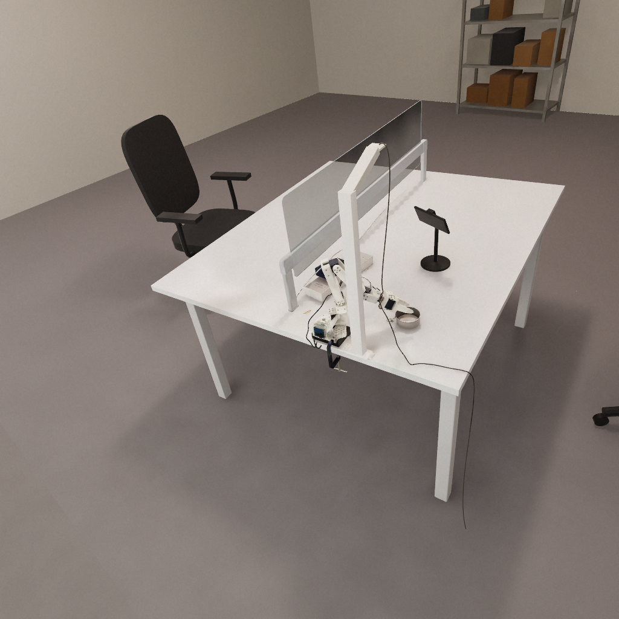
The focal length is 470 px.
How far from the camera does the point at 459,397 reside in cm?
148.7

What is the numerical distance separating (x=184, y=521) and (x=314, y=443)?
2.036 feet

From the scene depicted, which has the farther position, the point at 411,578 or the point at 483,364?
the point at 483,364

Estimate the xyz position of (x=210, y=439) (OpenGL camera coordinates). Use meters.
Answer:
(-0.462, -0.609, -2.186)

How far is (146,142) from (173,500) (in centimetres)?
189.9

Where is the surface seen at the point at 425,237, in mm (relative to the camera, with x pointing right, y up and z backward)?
(479, 299, -1934)

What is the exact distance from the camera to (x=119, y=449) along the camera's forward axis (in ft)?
7.247

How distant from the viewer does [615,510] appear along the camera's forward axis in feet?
5.570

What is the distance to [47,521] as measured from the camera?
1.952m

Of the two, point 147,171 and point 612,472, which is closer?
point 612,472

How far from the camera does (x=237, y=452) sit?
2.110 meters

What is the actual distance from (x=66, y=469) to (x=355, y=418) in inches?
53.36

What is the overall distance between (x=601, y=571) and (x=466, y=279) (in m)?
1.061

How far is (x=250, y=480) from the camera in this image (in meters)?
1.986

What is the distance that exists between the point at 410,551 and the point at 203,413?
3.794 ft

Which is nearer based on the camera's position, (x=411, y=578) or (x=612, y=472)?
(x=411, y=578)

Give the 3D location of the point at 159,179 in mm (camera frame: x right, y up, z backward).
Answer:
(-873, 754, -2718)

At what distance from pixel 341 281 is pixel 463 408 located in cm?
94.1

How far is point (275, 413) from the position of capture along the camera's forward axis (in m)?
2.265

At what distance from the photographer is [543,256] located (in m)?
3.027

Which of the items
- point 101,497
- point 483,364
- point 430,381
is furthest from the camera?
point 483,364

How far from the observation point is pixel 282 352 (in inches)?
102.77

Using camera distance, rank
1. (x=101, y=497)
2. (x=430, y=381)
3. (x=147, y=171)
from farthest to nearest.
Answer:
(x=147, y=171) > (x=101, y=497) > (x=430, y=381)
